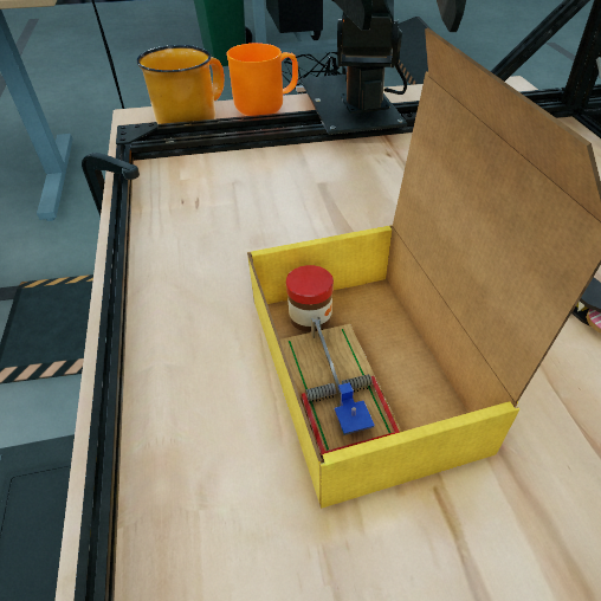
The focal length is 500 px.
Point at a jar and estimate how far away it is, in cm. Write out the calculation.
Position in the image: (308, 296)
Endpoints: (287, 298), (332, 298)
Size in the image = 332 - 287 = 45 px
True size ≈ 4.3 cm
Depth = focal length · true size / size in the image = 500 · 4.3 / 45 = 47.8 cm
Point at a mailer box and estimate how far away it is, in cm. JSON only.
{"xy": [465, 329], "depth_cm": 41.8}
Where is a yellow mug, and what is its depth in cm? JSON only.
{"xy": [187, 71], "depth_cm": 73.9}
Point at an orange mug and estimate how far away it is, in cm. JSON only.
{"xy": [251, 63], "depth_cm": 77.0}
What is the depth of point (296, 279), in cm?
48.4
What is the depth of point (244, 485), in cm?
40.0
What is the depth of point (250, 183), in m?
0.705
